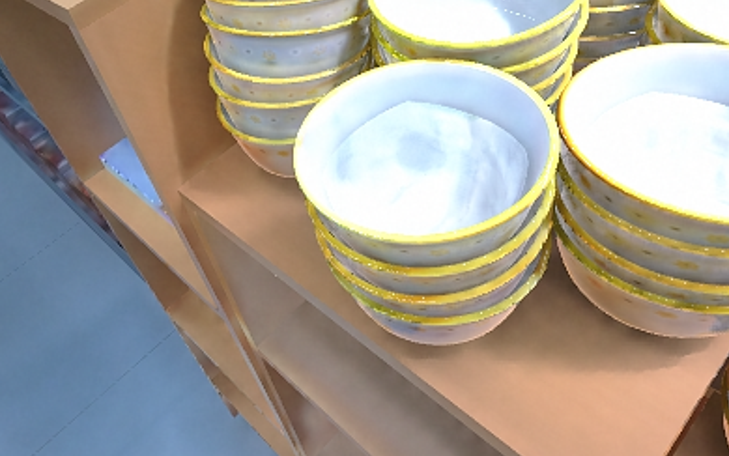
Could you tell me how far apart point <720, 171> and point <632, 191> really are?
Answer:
0.099 metres
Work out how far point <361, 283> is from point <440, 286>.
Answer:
0.037 metres
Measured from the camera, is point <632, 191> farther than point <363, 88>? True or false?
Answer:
false
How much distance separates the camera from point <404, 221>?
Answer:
0.322 metres
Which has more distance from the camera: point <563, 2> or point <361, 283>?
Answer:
point <563, 2>
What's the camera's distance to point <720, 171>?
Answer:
0.340 metres
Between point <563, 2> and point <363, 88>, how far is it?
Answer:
0.131 metres
